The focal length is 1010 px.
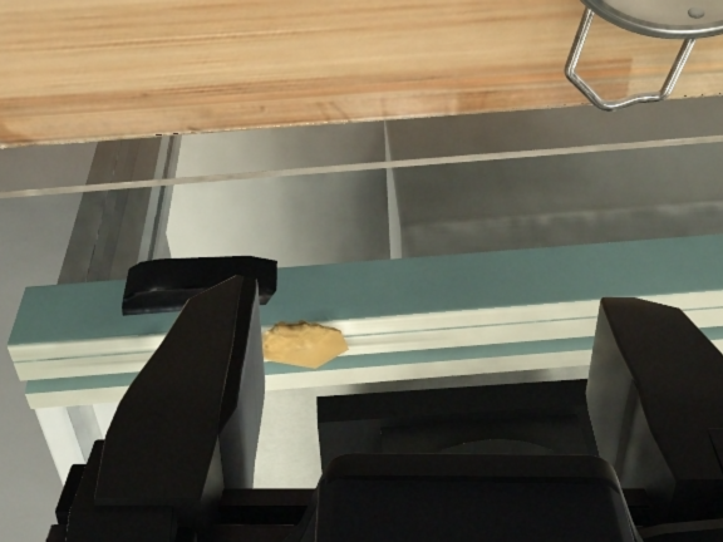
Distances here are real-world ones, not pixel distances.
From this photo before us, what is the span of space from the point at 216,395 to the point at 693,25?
216 millimetres

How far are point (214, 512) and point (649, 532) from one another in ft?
0.17

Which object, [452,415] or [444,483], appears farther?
[452,415]

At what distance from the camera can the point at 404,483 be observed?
90mm

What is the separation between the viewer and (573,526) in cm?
8.6

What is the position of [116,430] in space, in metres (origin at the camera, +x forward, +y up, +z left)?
(0.126, -0.020, 0.031)

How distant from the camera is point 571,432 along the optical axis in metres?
0.43

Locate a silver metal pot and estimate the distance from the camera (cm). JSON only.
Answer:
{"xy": [693, 13], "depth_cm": 29.4}

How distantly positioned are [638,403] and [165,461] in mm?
61

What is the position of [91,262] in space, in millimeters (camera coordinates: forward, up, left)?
(503, 4, 135)

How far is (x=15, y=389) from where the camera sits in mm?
1122

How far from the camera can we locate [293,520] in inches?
5.07

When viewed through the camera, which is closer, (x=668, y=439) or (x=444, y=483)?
(x=444, y=483)

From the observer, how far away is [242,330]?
5.71 inches

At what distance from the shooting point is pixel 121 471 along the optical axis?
0.12 metres

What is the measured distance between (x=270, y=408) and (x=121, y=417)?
38.0cm

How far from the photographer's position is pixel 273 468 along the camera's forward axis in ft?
1.75

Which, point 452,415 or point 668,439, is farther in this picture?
point 452,415
